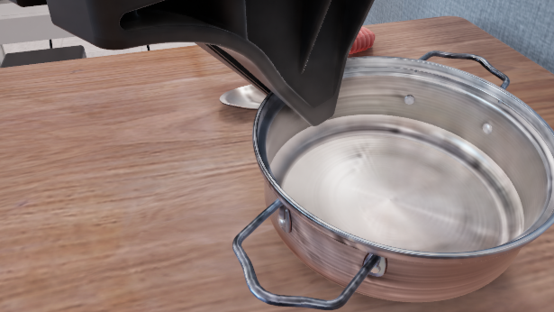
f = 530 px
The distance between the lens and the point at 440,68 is twenty centimetres.
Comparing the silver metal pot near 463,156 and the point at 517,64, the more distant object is the point at 517,64.
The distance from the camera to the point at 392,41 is thirty-eight centimetres.
